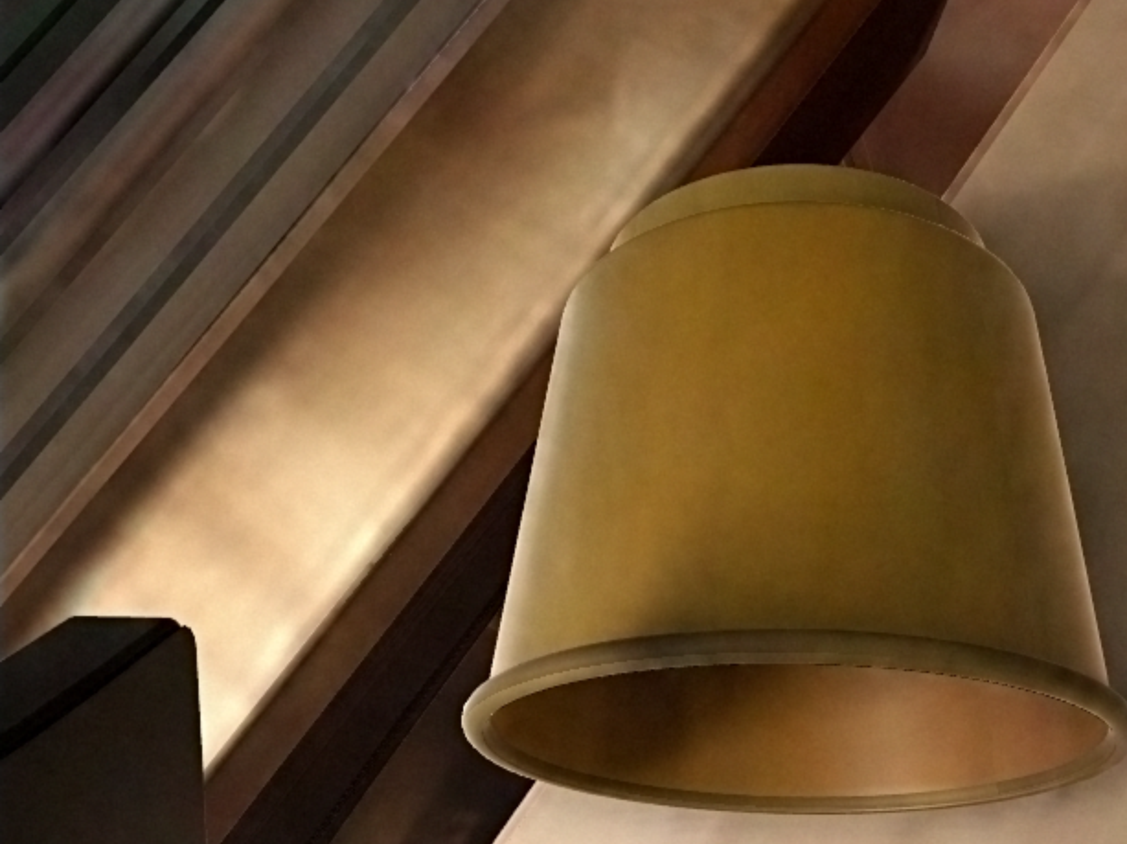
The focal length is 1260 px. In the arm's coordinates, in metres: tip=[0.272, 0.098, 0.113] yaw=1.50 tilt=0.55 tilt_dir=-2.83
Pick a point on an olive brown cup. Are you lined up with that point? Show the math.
Olive brown cup: pixel (769, 484)
Where the gripper would land: (910, 764)
Offset right in the image ~ -0.006 m
Offset up in the image ~ 0.020 m
Image right, in the arm's axes = (cos(yaw), sin(yaw)) = (cos(1.50), sin(1.50)) = (0.071, 0.997)
Image up, in the arm's axes = (-sin(yaw), cos(yaw)) = (-0.997, 0.071)
Move = offset right * image right + offset up * image up = -0.006 * (0.071, 0.997) + 0.020 * (-0.997, 0.071) = (-0.020, -0.005) m
Goal = tip + move = (0.272, 0.098) + (-0.020, -0.005) = (0.252, 0.093) m
Distance to move = sqrt((-0.020)**2 + (-0.005)**2) = 0.021 m
Lined up (within 0.02 m)? 0.021 >= 0.02, so no
